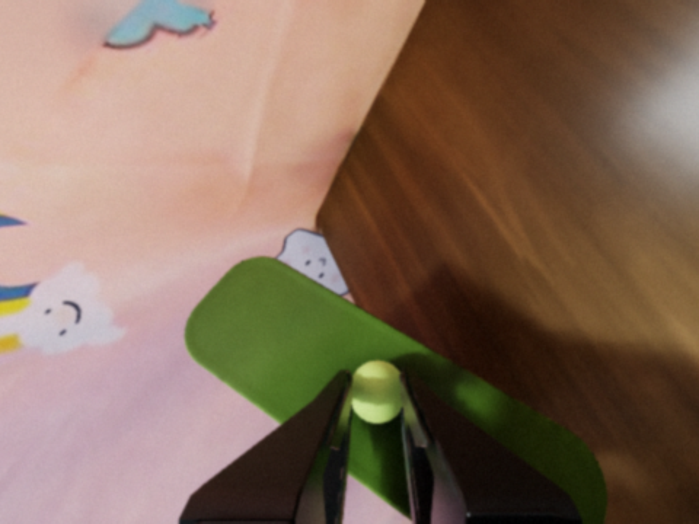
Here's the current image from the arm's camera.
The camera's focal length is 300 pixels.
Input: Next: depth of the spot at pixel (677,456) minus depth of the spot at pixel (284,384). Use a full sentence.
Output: The distance from the camera to the spot at pixel (677,456) exceeds that to the spot at pixel (284,384) by 2.3 cm.
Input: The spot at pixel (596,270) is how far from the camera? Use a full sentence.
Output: Looking through the camera, the spot at pixel (596,270) is about 18.2 cm away.
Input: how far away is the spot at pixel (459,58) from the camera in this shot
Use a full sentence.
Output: By my estimate, the spot at pixel (459,58) is 23.6 cm from the camera.
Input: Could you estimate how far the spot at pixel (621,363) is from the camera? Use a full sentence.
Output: The camera sees the spot at pixel (621,363) at a depth of 18.0 cm.
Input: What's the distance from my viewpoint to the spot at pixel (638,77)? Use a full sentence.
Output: Seen from the camera, the spot at pixel (638,77) lies at a depth of 15.1 cm.
